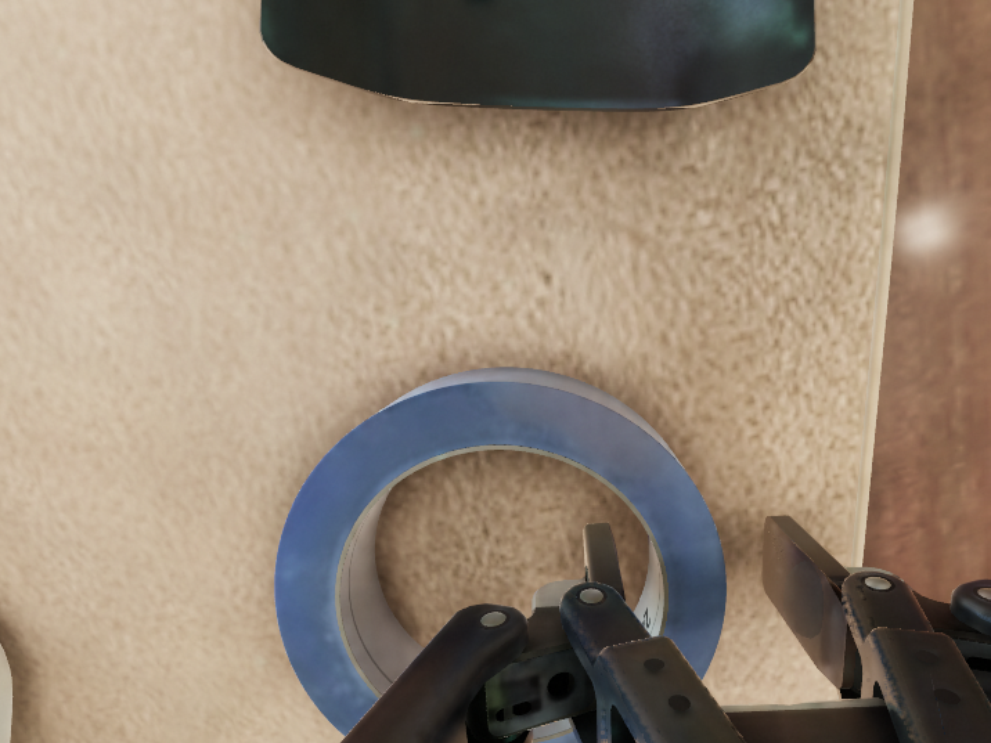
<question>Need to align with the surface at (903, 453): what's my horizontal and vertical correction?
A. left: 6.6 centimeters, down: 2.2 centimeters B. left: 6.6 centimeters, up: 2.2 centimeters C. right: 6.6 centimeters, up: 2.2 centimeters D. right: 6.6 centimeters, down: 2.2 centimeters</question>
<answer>C. right: 6.6 centimeters, up: 2.2 centimeters</answer>
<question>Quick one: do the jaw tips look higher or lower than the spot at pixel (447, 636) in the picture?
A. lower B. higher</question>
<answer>B. higher</answer>
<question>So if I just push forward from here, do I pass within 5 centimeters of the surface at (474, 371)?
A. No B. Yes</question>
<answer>A. No</answer>
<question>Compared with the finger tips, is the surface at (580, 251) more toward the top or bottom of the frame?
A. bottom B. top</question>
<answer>B. top</answer>
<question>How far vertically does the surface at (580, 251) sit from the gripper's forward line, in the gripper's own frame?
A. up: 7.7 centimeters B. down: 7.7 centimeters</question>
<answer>A. up: 7.7 centimeters</answer>
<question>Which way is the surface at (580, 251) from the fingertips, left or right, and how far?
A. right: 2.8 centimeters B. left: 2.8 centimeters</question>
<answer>B. left: 2.8 centimeters</answer>
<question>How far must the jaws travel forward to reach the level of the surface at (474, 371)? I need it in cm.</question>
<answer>0.5 centimeters</answer>
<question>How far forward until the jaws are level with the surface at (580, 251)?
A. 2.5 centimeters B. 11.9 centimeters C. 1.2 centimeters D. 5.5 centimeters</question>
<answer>C. 1.2 centimeters</answer>
